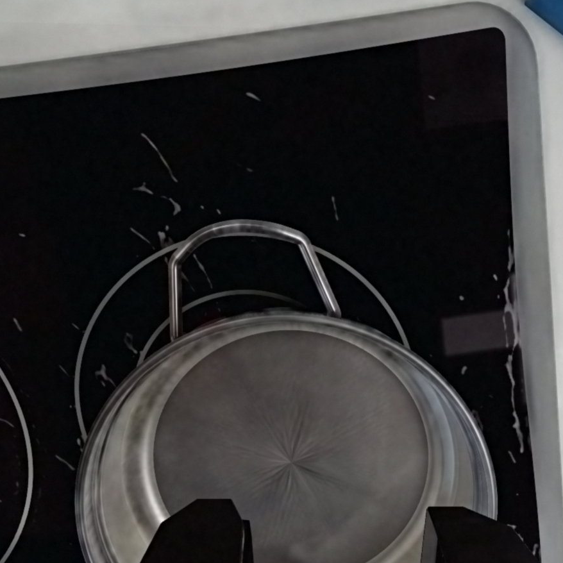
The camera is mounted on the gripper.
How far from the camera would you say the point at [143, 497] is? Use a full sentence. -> Relative to the camera, the point at [143, 497] sits at a depth of 20.6 cm.
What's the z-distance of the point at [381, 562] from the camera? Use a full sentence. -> The point at [381, 562] sits 20.8 cm from the camera.
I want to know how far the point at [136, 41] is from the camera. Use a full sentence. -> From where the picture was taken, the point at [136, 41] is about 18.8 cm away.
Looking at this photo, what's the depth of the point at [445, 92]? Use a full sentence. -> The distance from the camera to the point at [445, 92] is 18.3 cm.
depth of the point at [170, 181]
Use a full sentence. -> Measured from the camera, the point at [170, 181] is 19.1 cm away.
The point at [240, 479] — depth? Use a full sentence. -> The camera's distance to the point at [240, 479] comes out to 20.5 cm.
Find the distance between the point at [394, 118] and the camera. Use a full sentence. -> In camera coordinates, the point at [394, 118] has a depth of 18.5 cm.
